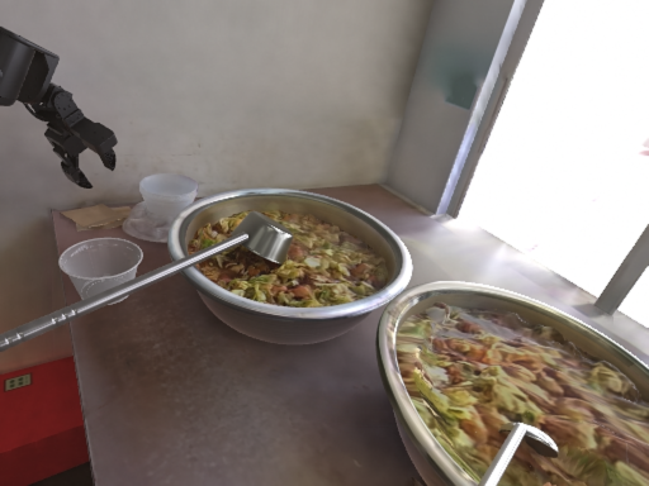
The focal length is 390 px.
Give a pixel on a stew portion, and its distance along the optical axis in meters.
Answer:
[360,258], 0.928 meters

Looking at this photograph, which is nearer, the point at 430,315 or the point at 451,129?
the point at 430,315

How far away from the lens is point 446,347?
2.284 feet

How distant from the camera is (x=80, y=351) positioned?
27.10 inches

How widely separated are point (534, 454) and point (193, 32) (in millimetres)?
1157

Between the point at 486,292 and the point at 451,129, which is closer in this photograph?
the point at 486,292

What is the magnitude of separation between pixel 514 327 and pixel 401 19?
3.529 feet

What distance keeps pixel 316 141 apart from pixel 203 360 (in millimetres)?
908

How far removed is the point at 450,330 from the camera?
0.746 metres

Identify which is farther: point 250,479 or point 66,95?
point 66,95

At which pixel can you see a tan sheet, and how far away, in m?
(96, 215), 1.046 m

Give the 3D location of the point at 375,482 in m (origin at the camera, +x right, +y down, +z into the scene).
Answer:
(0.077, 0.360, 0.586)

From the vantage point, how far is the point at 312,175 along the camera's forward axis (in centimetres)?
146.0

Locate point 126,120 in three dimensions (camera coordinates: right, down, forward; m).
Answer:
(-0.528, -0.326, 1.041)

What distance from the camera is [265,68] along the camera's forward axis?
1167mm

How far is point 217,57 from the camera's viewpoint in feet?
3.546

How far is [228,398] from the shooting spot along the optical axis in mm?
663

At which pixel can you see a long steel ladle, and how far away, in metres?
(266, 234), 0.796 metres

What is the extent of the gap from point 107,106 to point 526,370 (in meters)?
1.117

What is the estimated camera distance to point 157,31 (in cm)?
97.7
